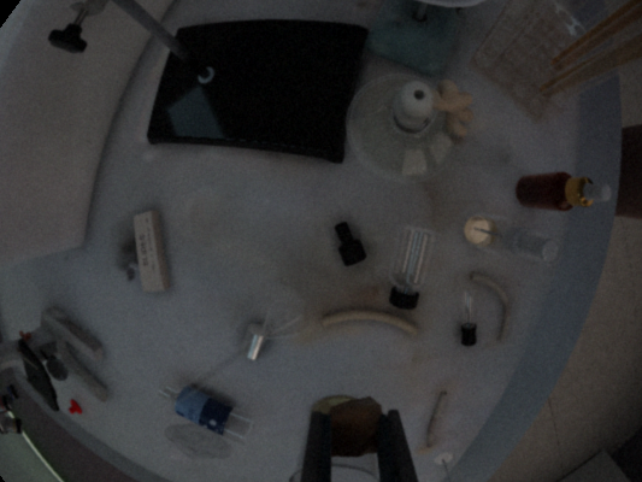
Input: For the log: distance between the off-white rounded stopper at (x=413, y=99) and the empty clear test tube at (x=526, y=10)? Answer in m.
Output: approximately 0.119 meters
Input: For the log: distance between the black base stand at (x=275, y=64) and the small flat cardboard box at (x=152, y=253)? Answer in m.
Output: approximately 0.204 meters
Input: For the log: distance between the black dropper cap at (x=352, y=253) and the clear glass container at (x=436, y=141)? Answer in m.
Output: approximately 0.101 meters
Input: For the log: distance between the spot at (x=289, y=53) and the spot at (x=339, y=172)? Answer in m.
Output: approximately 0.113 meters
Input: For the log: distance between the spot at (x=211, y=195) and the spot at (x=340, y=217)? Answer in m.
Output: approximately 0.116 meters
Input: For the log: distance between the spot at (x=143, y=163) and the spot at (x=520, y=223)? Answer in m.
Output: approximately 0.367 meters
